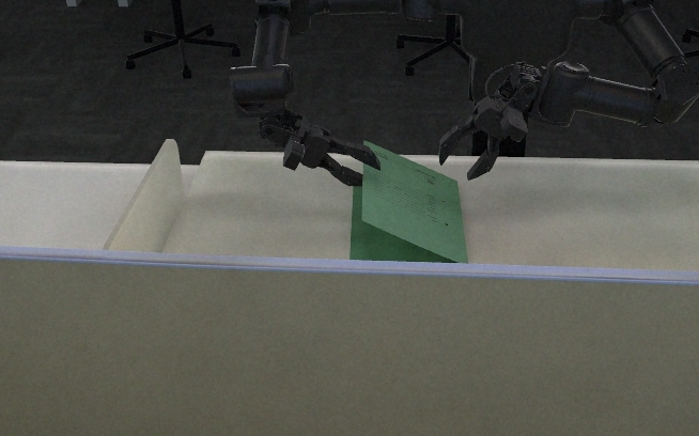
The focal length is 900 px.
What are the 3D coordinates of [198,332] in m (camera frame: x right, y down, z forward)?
(-0.274, 0.208, 1.637)

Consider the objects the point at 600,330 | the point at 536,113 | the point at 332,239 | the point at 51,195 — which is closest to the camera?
the point at 600,330

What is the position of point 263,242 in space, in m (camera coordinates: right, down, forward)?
(-0.197, 0.055, 2.068)

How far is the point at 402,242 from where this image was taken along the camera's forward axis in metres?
2.052

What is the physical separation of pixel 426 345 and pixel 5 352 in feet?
2.619

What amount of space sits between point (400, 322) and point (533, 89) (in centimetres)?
60.1

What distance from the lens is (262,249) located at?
2.044 meters

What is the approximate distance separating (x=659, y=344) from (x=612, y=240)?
0.512m

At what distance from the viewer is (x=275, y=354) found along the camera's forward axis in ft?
5.405

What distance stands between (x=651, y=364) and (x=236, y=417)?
0.774m

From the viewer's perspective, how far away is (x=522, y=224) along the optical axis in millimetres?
2099

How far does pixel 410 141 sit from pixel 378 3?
1.886m

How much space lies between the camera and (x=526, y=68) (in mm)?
1903

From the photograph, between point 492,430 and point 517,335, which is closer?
point 517,335

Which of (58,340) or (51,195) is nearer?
(58,340)

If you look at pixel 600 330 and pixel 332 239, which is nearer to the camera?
pixel 600 330

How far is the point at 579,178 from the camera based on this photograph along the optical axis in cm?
225.9

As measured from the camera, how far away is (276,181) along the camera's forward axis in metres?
2.287

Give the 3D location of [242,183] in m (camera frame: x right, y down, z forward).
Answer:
(-0.272, -0.088, 2.283)

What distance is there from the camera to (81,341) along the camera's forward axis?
167.8 centimetres

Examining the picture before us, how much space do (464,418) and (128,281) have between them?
66.7cm

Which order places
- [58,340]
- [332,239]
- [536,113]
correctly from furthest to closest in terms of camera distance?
[332,239], [536,113], [58,340]

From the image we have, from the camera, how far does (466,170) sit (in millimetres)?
2307
